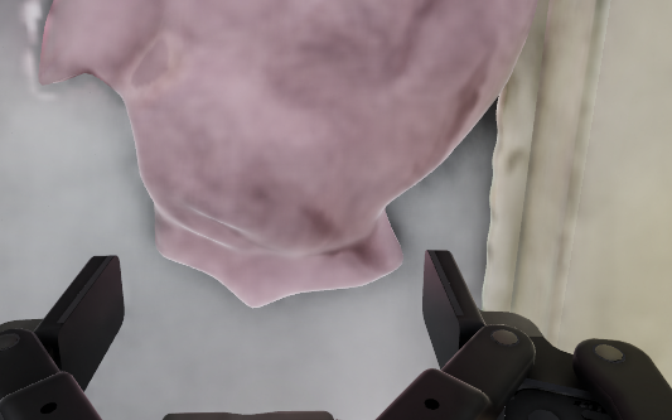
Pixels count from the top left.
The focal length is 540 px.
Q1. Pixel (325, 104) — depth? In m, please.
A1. 0.146 meters

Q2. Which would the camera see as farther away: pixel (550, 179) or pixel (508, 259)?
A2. pixel (508, 259)

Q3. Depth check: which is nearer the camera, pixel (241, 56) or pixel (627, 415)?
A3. pixel (627, 415)

